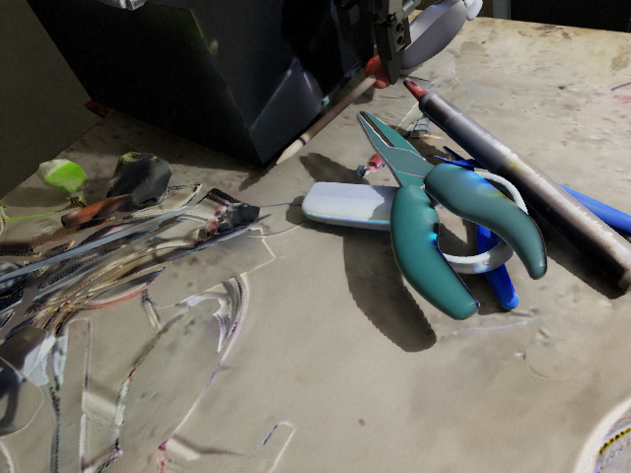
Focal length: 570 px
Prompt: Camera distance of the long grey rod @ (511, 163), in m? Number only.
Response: 0.315

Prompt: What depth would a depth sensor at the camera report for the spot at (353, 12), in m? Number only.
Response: 0.377

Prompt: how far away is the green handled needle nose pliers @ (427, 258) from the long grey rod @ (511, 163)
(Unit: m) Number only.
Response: 0.082

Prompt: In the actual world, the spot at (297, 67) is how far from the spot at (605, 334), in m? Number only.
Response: 0.266

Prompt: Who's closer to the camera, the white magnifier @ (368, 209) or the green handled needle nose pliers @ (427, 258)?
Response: green handled needle nose pliers

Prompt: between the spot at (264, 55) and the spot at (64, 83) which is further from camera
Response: spot at (64, 83)

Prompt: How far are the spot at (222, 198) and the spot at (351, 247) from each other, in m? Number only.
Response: 0.117

